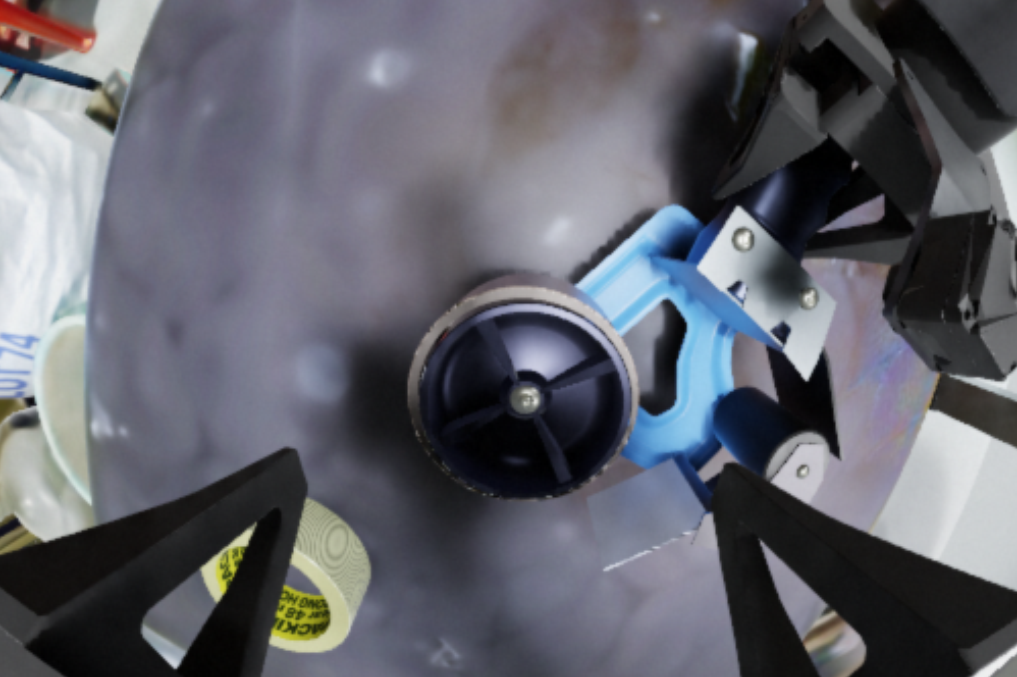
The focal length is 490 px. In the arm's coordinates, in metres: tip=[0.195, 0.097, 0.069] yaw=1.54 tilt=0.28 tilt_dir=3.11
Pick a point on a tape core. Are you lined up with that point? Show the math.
Tape core: pixel (543, 288)
Where the gripper would land: (513, 388)
Error right in the image ≈ 0.009 m
Error up in the image ≈ 0.037 m
Image right, in the arm's axes = (cos(yaw), sin(yaw)) = (cos(1.54), sin(1.54)) = (0.031, 1.000)
Image up, in the arm's axes = (-sin(yaw), cos(yaw)) = (-1.000, 0.031)
Move = error right · image right + error up · image up = 0.009 · (0.031, 1.000) + 0.037 · (-1.000, 0.031) = (-0.037, 0.010) m
Target = tip + move = (0.195, 0.097) + (-0.037, 0.010) = (0.158, 0.107) m
Distance to move = √((-0.037)² + 0.010²) = 0.038 m
Lined up (within 0.02 m)? 0.038 ≥ 0.02, so no
